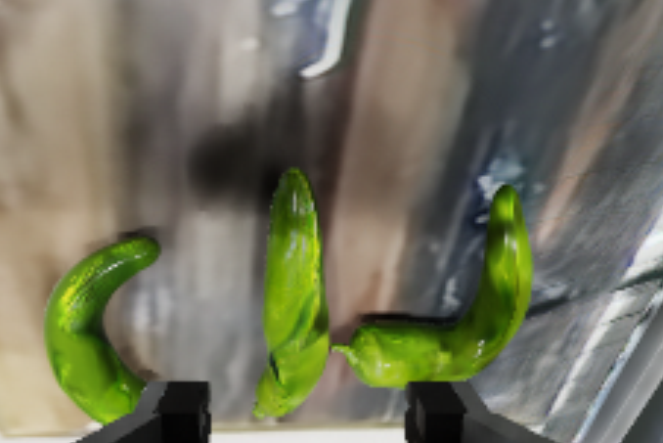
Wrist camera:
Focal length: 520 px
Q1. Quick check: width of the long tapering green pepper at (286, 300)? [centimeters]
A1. 3.2 centimeters.

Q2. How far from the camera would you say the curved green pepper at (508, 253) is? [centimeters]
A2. 28.2 centimeters.

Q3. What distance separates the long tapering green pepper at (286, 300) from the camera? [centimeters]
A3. 26.2 centimeters.

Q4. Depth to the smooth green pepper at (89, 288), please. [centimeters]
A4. 25.4 centimeters.

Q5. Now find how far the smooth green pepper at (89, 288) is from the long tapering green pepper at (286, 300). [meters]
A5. 0.097 meters.

